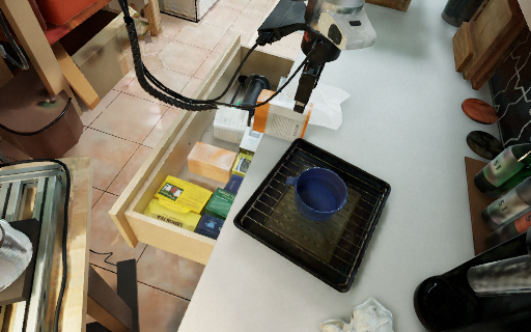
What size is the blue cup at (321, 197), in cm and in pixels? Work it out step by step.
Physical size ~ 11.2 cm
Edges: (303, 170), (333, 215)
Apparent size = sqrt((333 - 303)**2 + (215 - 170)**2) = 54 px
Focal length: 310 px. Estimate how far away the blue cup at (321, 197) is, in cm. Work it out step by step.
Depth = focal length * physical size / apparent size = 310 * 11.2 / 54 = 64.3 cm
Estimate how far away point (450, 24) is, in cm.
128.5
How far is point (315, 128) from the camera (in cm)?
84.5
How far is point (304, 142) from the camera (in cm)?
77.5
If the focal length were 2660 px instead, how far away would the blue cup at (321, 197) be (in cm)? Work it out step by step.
Depth = focal length * physical size / apparent size = 2660 * 11.2 / 54 = 551.7 cm
